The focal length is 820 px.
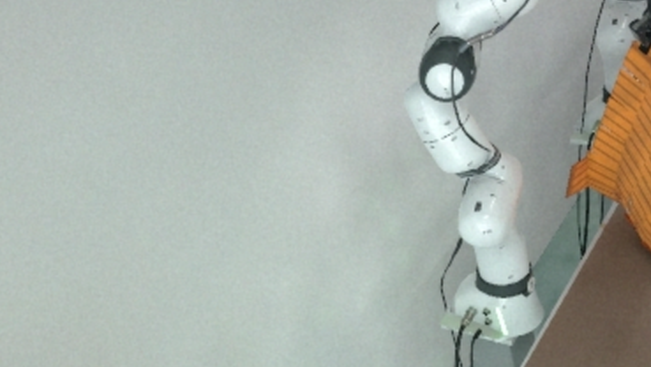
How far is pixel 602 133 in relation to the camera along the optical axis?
5.868 feet

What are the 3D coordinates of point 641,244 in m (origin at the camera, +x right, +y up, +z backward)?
(0.706, -0.136, -1.815)

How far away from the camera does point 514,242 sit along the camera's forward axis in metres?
1.695

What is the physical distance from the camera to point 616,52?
2.130m

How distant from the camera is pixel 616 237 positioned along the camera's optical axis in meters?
1.857

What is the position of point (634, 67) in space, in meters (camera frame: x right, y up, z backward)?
(0.618, 0.230, -1.633)

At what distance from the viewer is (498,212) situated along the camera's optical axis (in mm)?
1609

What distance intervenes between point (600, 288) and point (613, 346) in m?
0.172

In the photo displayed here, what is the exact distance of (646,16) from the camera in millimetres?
1489

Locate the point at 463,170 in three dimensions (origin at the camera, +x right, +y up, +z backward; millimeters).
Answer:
(278, 26, -1636)

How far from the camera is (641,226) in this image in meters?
1.755

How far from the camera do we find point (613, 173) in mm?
1826

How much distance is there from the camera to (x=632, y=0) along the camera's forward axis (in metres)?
2.169
